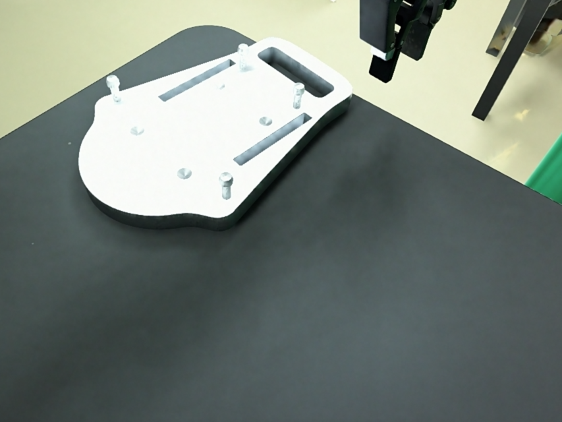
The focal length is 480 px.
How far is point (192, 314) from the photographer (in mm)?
365

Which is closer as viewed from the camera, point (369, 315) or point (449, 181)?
point (369, 315)

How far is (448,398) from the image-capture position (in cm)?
34.2

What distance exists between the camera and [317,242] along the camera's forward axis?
41.2 centimetres

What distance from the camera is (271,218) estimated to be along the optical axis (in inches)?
16.66

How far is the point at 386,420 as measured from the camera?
0.33 m

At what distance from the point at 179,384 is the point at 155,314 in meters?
0.06

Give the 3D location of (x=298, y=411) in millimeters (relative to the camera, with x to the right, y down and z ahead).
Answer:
(12, 137, 329)

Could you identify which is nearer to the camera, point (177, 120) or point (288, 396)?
point (288, 396)

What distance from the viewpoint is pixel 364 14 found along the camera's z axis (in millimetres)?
373

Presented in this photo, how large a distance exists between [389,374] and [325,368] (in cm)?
4.7

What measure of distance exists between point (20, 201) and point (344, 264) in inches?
11.19

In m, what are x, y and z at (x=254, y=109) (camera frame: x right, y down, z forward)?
(-0.026, -0.100, 0.475)

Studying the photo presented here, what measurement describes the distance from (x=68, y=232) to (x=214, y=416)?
195mm

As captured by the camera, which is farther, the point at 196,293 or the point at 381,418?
the point at 196,293

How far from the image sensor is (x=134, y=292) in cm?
37.2

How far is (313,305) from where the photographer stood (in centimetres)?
37.7
